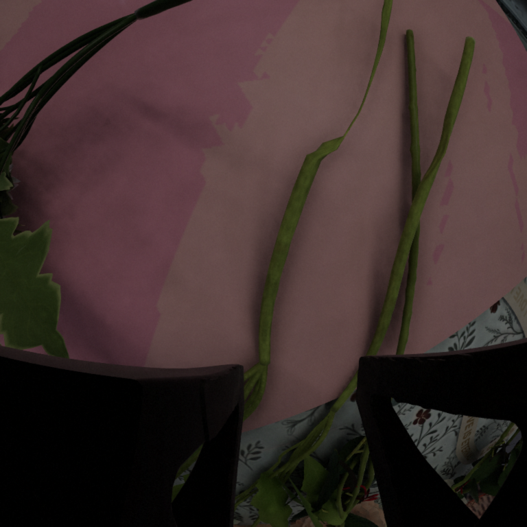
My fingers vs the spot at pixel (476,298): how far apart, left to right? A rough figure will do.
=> right by 13 centimeters
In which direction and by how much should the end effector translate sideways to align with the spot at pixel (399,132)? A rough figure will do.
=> right by 6 centimeters
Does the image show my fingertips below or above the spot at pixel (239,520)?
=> above
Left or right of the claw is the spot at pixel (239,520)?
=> left
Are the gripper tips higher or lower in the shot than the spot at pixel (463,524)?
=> higher
